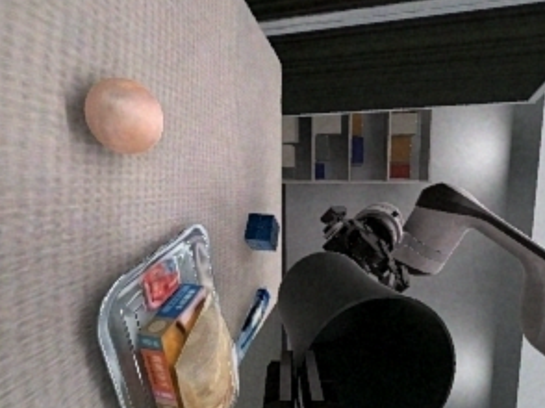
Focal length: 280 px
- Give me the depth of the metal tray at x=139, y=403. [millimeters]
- about 293 mm
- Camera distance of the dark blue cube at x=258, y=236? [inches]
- about 22.2 in
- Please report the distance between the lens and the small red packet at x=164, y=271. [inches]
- about 12.2 in
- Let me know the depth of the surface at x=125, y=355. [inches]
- about 10.8 in
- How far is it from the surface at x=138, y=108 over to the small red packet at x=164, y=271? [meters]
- about 0.172 m
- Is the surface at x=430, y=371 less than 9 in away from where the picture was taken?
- yes
